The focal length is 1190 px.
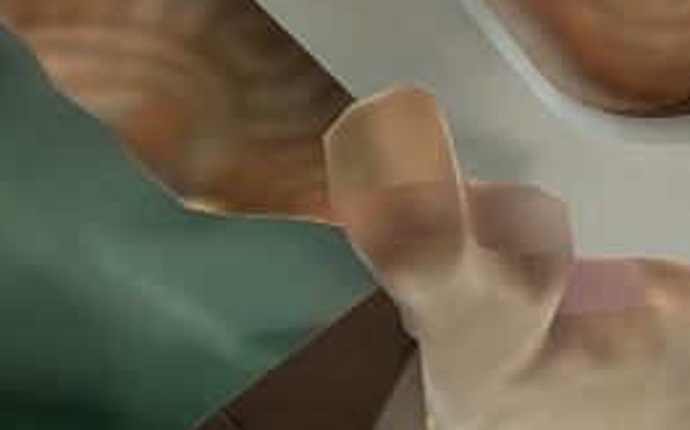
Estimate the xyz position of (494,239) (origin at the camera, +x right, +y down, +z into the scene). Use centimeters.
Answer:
(1.2, 0.2, 9.2)

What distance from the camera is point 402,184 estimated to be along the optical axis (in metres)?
0.085

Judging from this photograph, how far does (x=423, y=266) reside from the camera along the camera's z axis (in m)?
0.085

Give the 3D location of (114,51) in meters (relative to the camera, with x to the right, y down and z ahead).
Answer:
(-0.023, -0.017, 0.122)

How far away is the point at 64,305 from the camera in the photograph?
167mm

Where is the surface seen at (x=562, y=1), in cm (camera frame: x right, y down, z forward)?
(2.2, -2.1, 11.6)

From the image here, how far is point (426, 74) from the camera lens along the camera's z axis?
4.60 inches

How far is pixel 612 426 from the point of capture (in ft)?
0.337

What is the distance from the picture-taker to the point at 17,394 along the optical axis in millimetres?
187

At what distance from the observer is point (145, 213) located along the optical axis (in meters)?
0.150

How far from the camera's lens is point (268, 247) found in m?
0.154

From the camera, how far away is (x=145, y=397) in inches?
7.31
